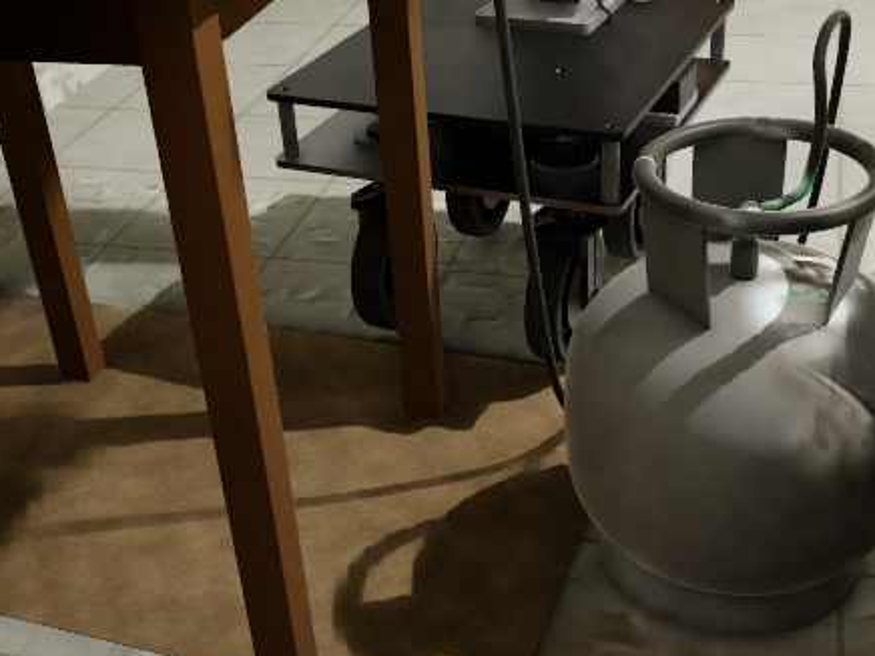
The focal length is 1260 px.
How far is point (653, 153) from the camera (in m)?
1.176
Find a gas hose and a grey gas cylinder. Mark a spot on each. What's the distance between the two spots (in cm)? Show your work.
Gas hose: at (803, 189), depth ~ 118.2 cm
Grey gas cylinder: at (761, 506), depth ~ 112.9 cm
Difference in the image plane ~ 29.7 cm
Depth difference = 118.2 - 112.9 = 5.3 cm
Distance = sqrt(difference in the image plane**2 + depth difference**2) = sqrt(29.7**2 + 5.3**2) = 30.2 cm
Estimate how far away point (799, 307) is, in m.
1.151
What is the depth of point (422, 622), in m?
1.309
